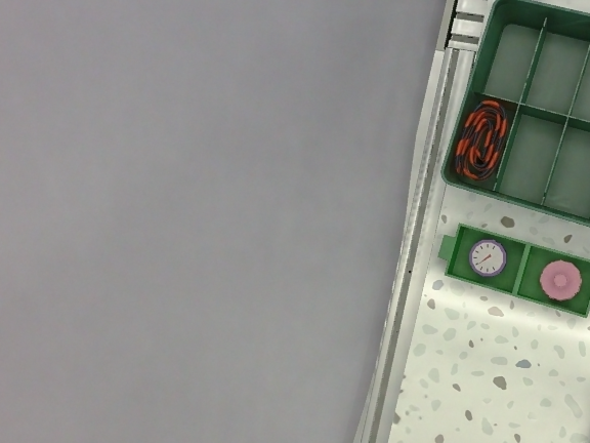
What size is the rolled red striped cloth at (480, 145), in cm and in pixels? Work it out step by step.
Real span ≈ 9.6 cm
Endpoints: (470, 178), (495, 102)
Span in pixels = √((495 - 470)² + (178 - 102)²) = 80 px
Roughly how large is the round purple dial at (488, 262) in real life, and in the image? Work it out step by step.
Real span ≈ 4.6 cm
Endpoints: (488, 239), (488, 276)
Span in pixels = 276 - 239 = 37 px
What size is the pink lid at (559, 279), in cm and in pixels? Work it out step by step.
Real span ≈ 4.6 cm
Endpoints: (546, 266), (574, 294)
Span in pixels = √((574 - 546)² + (294 - 266)²) = 40 px
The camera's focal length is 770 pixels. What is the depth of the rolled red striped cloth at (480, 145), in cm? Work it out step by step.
Depth = focal length × real span / span in pixels = 770 × 9.6 / 80 = 92.4 cm
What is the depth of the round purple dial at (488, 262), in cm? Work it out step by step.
Depth = focal length × real span / span in pixels = 770 × 4.6 / 37 = 95.7 cm
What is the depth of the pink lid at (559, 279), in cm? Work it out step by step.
Depth = focal length × real span / span in pixels = 770 × 4.6 / 40 = 88.5 cm
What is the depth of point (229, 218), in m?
0.558
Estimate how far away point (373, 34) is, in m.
0.787
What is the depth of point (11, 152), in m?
0.341
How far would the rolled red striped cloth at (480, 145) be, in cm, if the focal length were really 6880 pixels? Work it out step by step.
Depth = focal length × real span / span in pixels = 6880 × 9.6 / 80 = 825.6 cm
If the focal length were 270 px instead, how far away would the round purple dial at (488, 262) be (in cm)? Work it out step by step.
Depth = focal length × real span / span in pixels = 270 × 4.6 / 37 = 33.6 cm
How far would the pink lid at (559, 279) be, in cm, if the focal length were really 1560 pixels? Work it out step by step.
Depth = focal length × real span / span in pixels = 1560 × 4.6 / 40 = 179.4 cm
